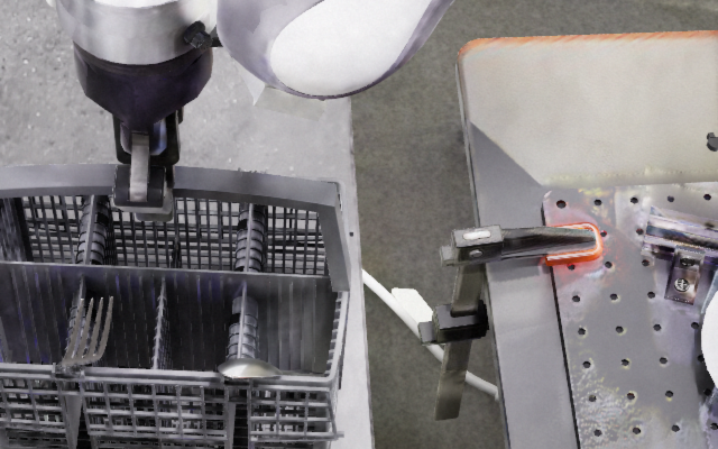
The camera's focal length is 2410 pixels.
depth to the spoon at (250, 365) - 1.41 metres
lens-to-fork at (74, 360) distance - 1.41 metres
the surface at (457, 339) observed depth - 1.69 metres
